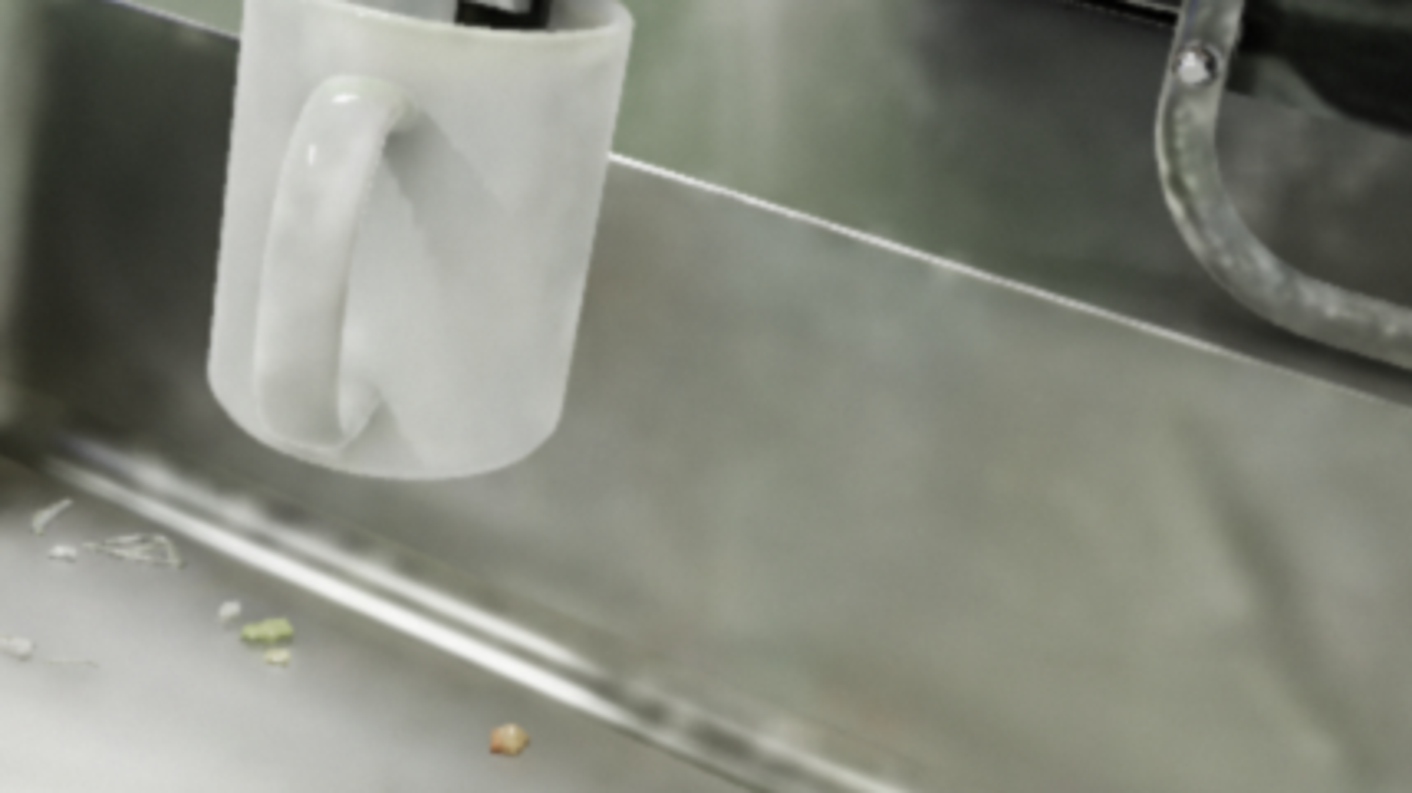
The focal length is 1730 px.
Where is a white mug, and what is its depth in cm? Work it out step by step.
Pixel: (422, 192)
Opposite edges: (227, 193), (595, 230)
Size in the image = sqrt((595 - 227)**2 + (230 - 193)**2) = 370 px
Actual size ~ 8.0 cm
Depth = focal length * actual size / size in the image = 1730 * 8.0 / 370 = 37.4 cm
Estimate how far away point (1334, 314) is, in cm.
44.7
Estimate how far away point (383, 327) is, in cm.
36.0
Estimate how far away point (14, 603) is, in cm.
52.3
